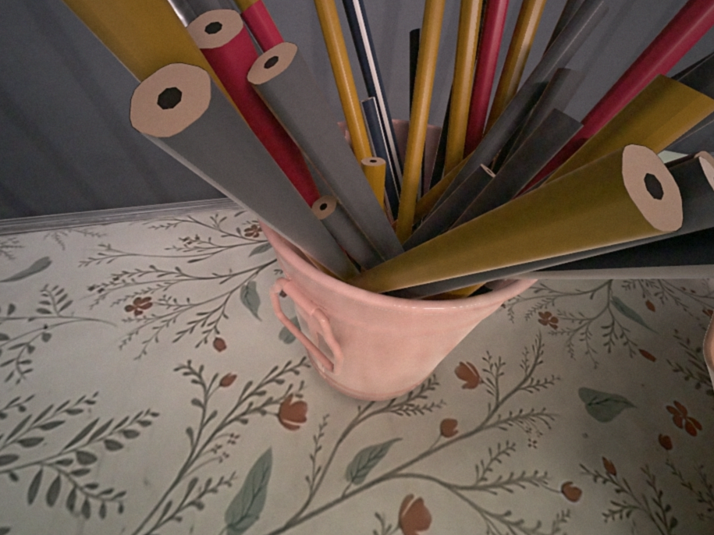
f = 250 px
lens-to-pink pencil cup at <359, 353> distance	3.5 inches
the surface at <677, 14> range from camera	1.8 inches
the surface at <253, 436> camera distance	5.4 inches
the pink pencil cup at <359, 353> to the surface at <180, 290> straight line	6.2 inches
dist the surface at <253, 436> to the surface at <406, 17>	12.0 inches
